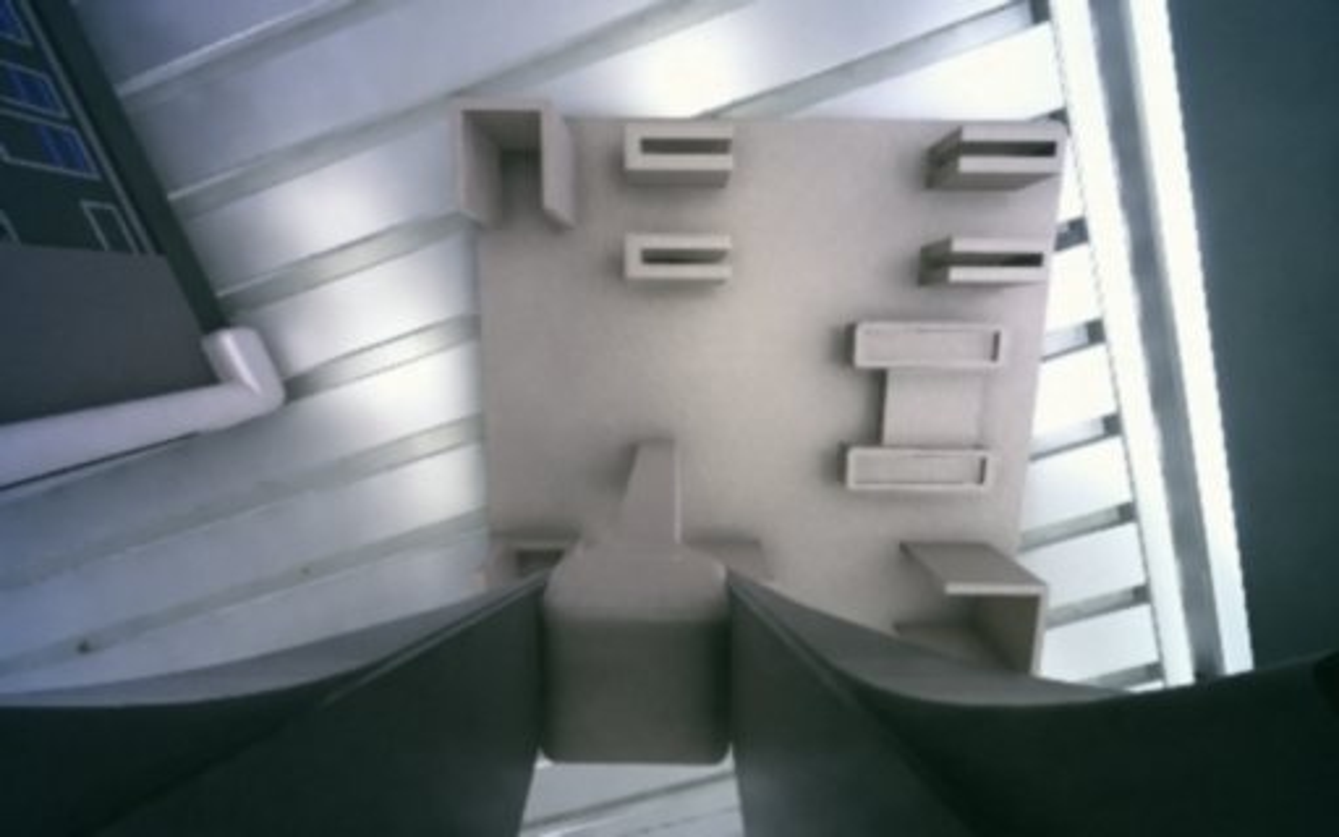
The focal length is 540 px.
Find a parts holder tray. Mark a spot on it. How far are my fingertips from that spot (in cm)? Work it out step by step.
Where the fingertips would meet: at (636, 587), depth ≈ 10.6 cm
Parts holder tray: at (660, 278), depth ≈ 18.4 cm
Ahead = object depth − fingertip depth = 18.4 − 10.6 = 7.8 cm
Right of the fingertips ≈ 0.3 cm
Down from the fingertips ≈ -8.0 cm
Total distance = √(ahead² + right² + down²) = √(7.8² + 0.3² + (-8.0)²) = 11.2 cm
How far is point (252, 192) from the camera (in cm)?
22.1
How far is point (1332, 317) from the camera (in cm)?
96.6
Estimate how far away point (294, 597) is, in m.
0.250
